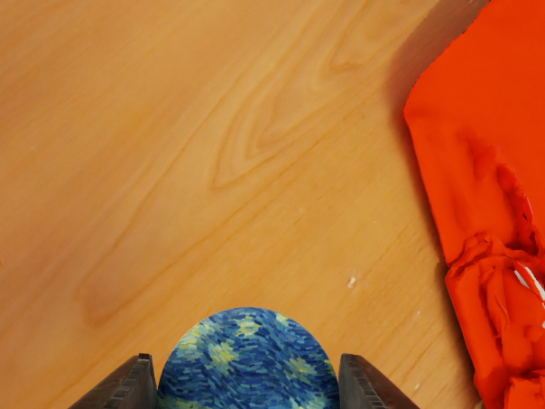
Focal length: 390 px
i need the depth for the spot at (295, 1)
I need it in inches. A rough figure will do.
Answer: 10 in.
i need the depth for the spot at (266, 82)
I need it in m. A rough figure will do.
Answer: 0.23 m.
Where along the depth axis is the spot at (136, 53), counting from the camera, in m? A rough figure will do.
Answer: 0.23 m.
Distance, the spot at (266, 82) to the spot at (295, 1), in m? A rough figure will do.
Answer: 0.06 m.
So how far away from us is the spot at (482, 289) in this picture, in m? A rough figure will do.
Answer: 0.20 m.
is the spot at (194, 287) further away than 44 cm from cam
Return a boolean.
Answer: False
